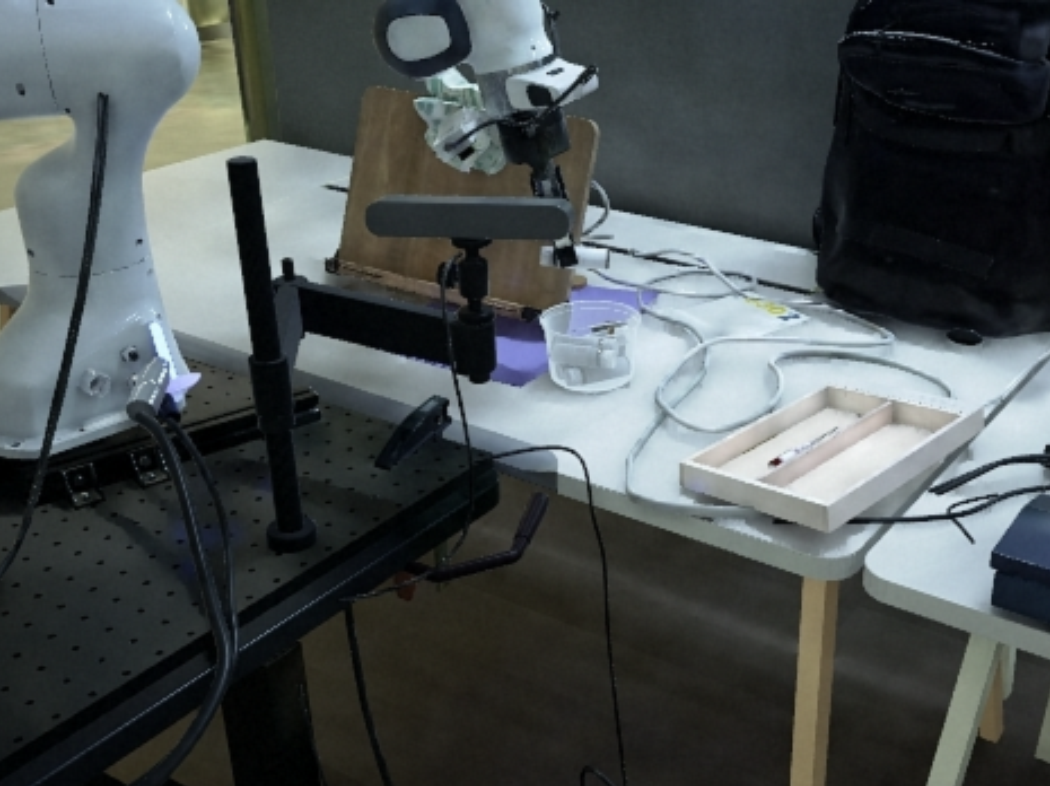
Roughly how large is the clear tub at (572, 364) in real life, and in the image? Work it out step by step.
True size ≈ 10.3 cm
Opposite edges: (546, 346), (636, 346)
Apparent size = 636 - 546 = 90 px
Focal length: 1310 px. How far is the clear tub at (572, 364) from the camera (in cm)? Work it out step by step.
Distance from the camera = focal length · true size / apparent size = 1310 · 10.3 / 90 = 149.9 cm
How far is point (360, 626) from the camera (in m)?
2.327
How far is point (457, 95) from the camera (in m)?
1.720
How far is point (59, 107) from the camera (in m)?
1.169
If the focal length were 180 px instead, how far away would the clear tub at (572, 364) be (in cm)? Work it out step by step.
Distance from the camera = focal length · true size / apparent size = 180 · 10.3 / 90 = 20.6 cm
